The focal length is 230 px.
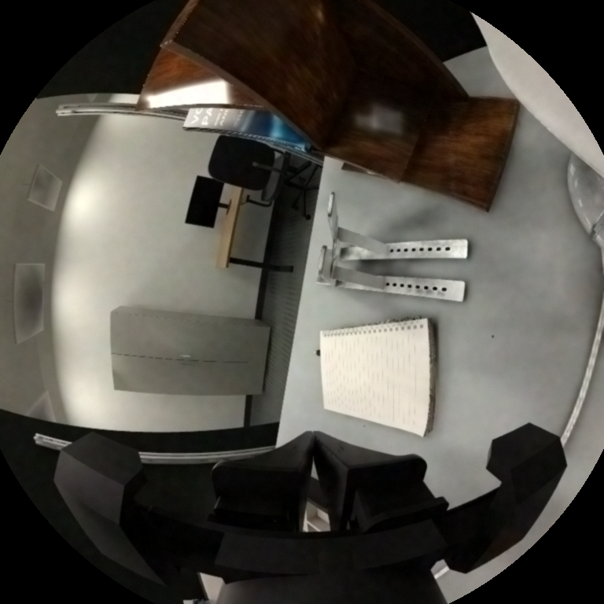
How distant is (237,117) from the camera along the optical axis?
251 millimetres

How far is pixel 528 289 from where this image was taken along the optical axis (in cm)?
13.6

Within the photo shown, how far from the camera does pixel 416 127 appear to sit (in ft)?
0.68

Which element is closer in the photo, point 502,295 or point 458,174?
point 502,295

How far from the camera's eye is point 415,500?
45 mm

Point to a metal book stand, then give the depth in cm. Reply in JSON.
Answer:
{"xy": [333, 254], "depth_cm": 23.1}

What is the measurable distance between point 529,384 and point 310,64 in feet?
1.14

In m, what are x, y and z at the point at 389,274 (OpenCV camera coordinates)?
(0.116, -0.036, 0.291)

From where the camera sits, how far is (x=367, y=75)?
198mm

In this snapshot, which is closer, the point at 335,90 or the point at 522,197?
the point at 522,197

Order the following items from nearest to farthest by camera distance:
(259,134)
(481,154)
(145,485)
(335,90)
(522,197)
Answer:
(522,197), (481,154), (335,90), (259,134), (145,485)

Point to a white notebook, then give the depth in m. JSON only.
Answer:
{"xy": [397, 359], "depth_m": 0.245}

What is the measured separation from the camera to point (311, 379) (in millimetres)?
422

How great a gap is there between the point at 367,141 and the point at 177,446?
0.89m

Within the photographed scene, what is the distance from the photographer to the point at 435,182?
0.716 ft

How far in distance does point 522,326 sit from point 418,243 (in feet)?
0.50

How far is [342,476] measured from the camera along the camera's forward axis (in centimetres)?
6.1

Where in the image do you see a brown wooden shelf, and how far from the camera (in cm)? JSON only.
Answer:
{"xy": [363, 102], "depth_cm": 21.7}

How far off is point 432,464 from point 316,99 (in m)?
0.42

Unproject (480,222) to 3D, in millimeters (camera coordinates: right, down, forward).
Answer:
(186, -82, 180)
